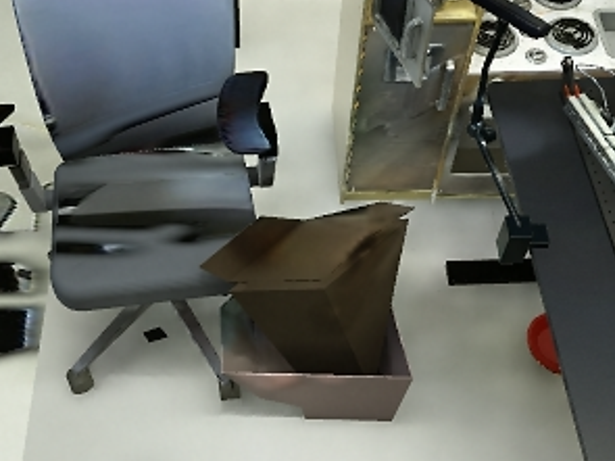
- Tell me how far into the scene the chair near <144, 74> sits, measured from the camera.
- 1.97 m
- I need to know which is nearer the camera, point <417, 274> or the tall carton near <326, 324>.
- the tall carton near <326, 324>
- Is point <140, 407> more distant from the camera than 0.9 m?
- yes
